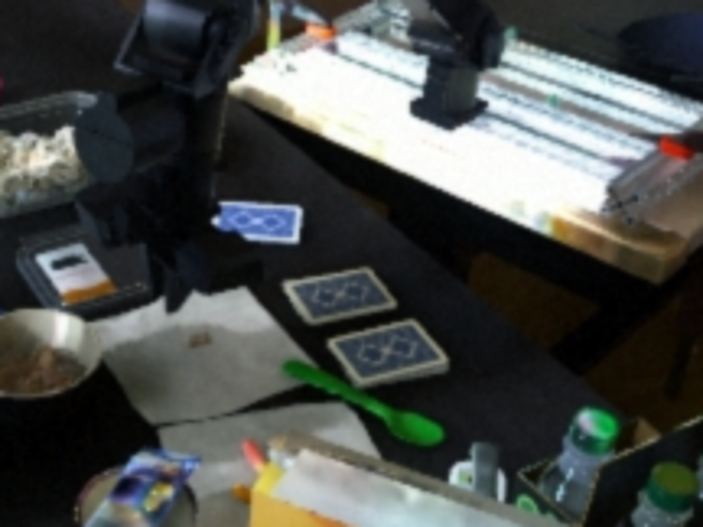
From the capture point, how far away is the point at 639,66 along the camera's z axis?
60.65 inches

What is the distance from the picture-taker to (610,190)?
4.182 ft

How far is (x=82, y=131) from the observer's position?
821mm

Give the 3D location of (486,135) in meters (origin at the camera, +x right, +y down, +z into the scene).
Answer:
(0.143, -0.141, 1.345)

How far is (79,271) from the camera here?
1.11 metres

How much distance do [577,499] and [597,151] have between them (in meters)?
0.66

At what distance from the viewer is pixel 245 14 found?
2.794 feet

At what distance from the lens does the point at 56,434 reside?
930 mm

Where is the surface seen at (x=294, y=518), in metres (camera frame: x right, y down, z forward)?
(-0.025, 0.111, 0.509)

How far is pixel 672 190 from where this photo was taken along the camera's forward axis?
1.32 meters

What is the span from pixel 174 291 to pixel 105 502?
0.750 feet

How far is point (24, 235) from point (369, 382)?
15.64 inches

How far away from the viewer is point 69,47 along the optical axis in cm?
152.7

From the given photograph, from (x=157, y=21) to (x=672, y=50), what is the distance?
84.0 cm

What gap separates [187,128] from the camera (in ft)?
2.87

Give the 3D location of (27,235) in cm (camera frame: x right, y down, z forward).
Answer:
(-33.0, -2.9, 116.0)
